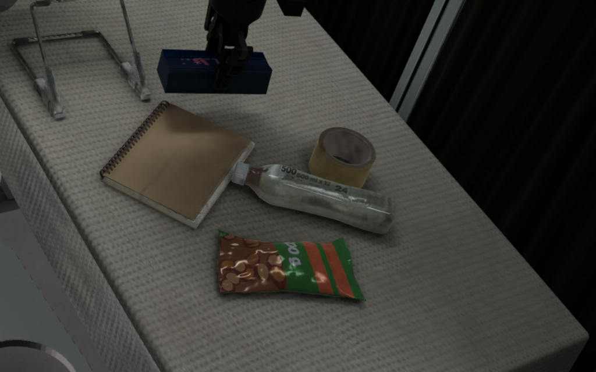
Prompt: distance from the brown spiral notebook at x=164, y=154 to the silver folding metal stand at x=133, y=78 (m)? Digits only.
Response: 0.17

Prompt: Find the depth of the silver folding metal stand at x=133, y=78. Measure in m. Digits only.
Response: 1.63

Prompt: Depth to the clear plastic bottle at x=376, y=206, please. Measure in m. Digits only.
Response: 1.53

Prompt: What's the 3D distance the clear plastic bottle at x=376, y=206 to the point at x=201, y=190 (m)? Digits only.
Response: 0.25

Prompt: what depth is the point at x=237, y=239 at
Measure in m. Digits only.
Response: 1.45

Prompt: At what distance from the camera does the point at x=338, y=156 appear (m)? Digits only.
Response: 1.66

